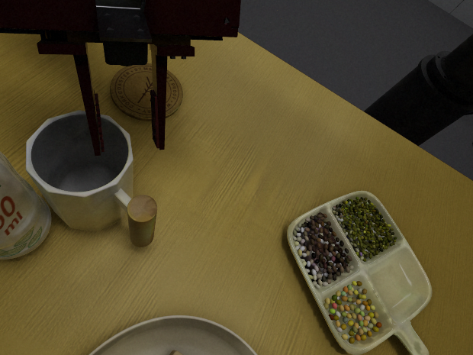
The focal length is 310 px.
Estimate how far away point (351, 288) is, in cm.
36.4
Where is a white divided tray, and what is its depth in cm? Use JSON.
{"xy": [399, 281], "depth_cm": 39.7}
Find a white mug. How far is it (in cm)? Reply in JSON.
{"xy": [91, 185], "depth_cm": 34.2}
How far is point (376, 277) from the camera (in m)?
0.391
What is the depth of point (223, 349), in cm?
30.3
